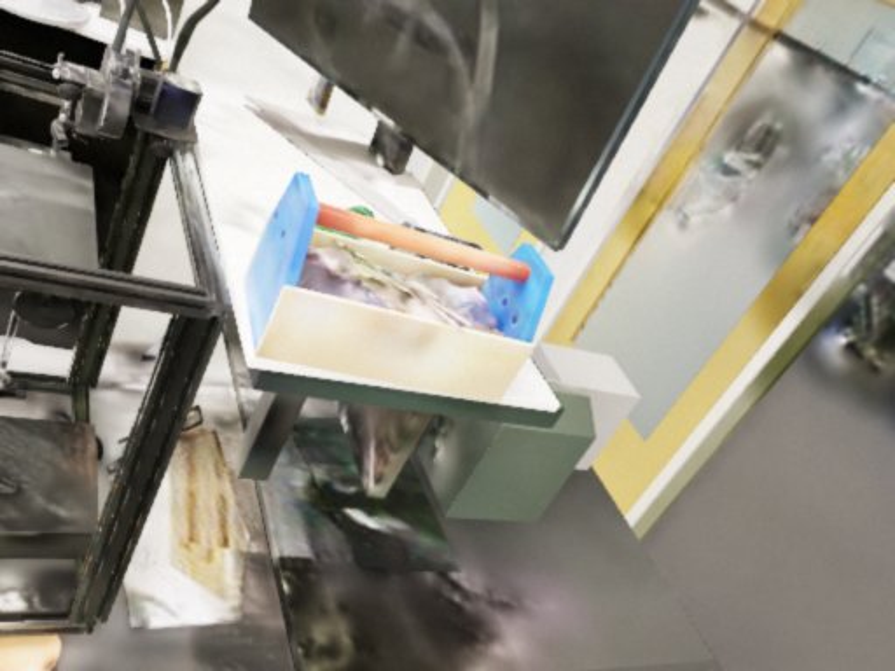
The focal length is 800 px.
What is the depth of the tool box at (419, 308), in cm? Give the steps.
Physical size ≈ 26.2 cm
Edges: (251, 256), (531, 343)
Size in the image = √((531 - 251)² + (343 - 256)²) = 293 px
Depth = focal length · physical size / size in the image = 800 · 26.2 / 293 = 71.5 cm
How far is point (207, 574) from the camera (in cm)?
104.1
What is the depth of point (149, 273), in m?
1.534
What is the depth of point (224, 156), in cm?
94.1
